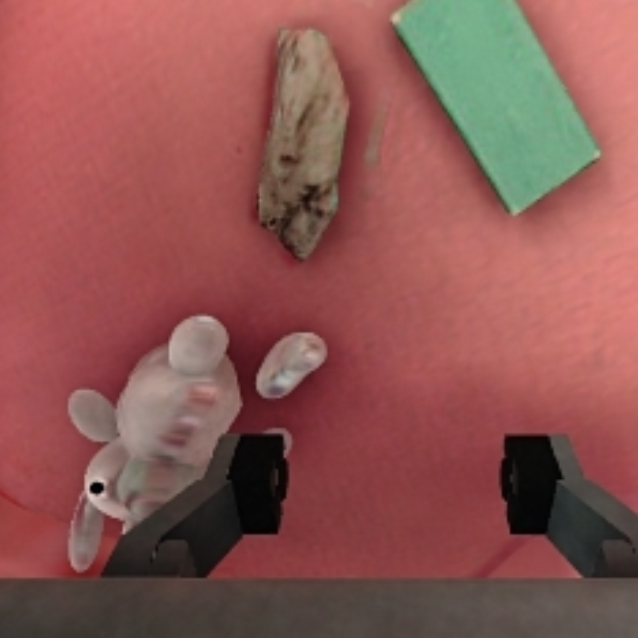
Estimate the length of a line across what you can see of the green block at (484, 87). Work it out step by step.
Physical size ≈ 3.0 cm
Opposite edges: (444, 112), (545, 50)
Size in pixels = √((545 - 444)² + (112 - 50)²) = 119 px
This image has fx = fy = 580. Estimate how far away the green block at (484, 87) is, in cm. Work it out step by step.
Distance = focal length · physical size / size in pixels = 580 · 3.0 / 119 = 14.6 cm
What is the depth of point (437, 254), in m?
0.182
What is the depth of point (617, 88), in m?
0.165
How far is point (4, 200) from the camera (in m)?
0.184
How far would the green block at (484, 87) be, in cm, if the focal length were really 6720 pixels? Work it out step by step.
Distance = focal length · physical size / size in pixels = 6720 · 3.0 / 119 = 169.4 cm
